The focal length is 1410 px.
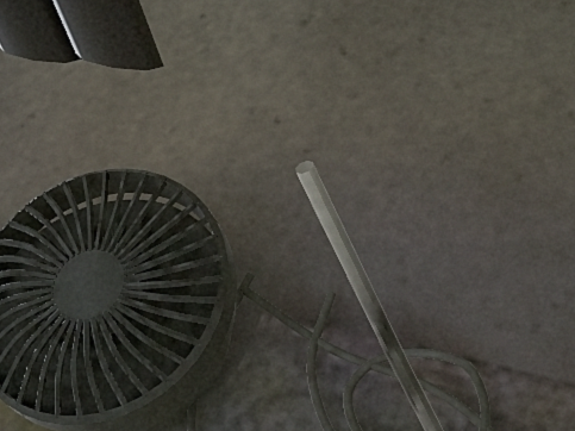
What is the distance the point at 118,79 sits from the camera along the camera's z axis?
1.275 meters

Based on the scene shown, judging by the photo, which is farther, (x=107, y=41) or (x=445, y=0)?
(x=445, y=0)

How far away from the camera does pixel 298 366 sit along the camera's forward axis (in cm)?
106.0

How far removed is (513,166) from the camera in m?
1.122

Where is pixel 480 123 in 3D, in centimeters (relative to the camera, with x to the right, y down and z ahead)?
(15.8, -7.6, 115.4)

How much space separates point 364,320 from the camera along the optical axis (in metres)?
1.070

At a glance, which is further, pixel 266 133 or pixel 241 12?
pixel 241 12

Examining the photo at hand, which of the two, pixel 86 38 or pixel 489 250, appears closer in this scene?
pixel 86 38

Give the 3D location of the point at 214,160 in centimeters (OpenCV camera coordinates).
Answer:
(-6.1, -4.7, 119.5)

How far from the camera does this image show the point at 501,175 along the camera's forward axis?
44.05 inches

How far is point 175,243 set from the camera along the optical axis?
108.3cm

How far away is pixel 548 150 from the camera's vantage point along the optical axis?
1.123 metres

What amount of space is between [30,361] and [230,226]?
0.698ft

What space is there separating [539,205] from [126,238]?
32.0cm

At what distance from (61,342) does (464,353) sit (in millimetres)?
299

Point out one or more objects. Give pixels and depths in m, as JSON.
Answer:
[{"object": "floor fan", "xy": [64, 318], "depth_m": 1.032}]

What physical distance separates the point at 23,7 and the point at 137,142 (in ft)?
3.602

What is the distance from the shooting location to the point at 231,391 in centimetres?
106.0
